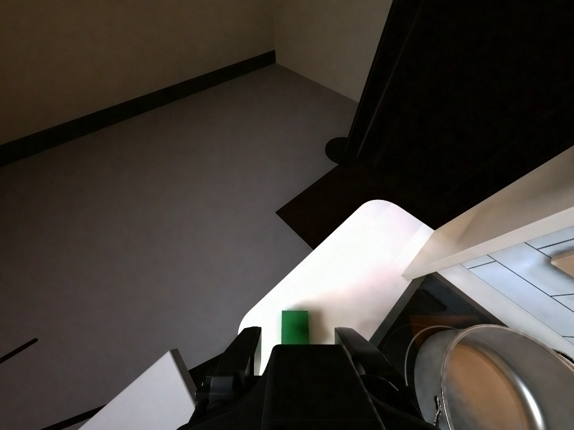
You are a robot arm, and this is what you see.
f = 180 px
**Could you estimate how much farther point (151,328) is from the camera than point (573,289)?**
roughly 50 cm

**Quick one: point (350,297) or point (16,387), which is farther out from the camera?**
point (16,387)

**What depth does the camera see point (125,77) at?**
roughly 121 cm

**Which one is closer up, point (198,135) or point (415,358)?**
point (415,358)

**I want to know how far point (573,289) is from point (415,358).**
roughly 16 cm

